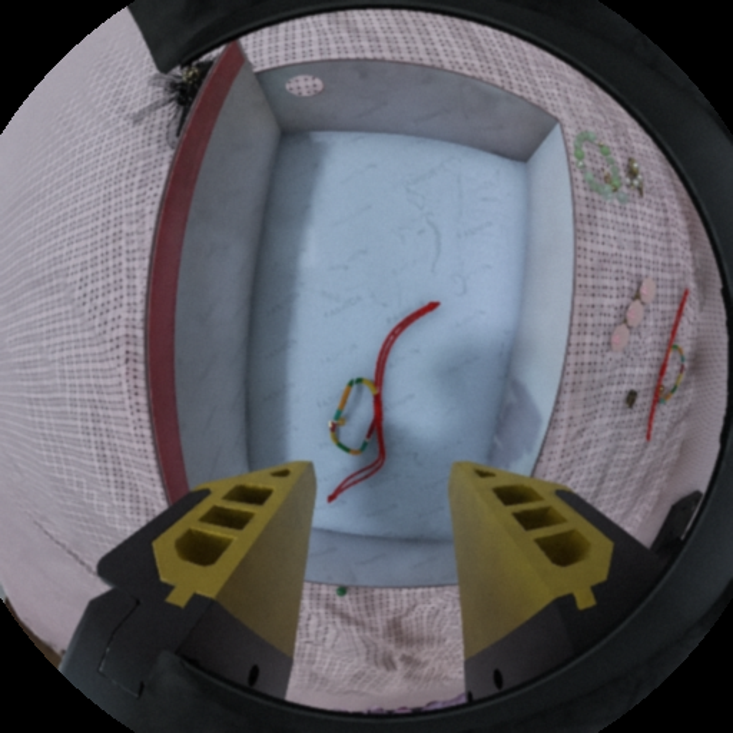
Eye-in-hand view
Input: Is the red rainbow string bracelet at pixel (664, 364) less than 300 mm from the camera? Return a boolean.
Output: true
Input: What's the depth to the pink flower hair clip at pixel (644, 292) in millimetres?
Output: 146
Input: Q: distance between point (204, 428) and the red rainbow string bracelet at pixel (664, 364) in millimetres?
Output: 329
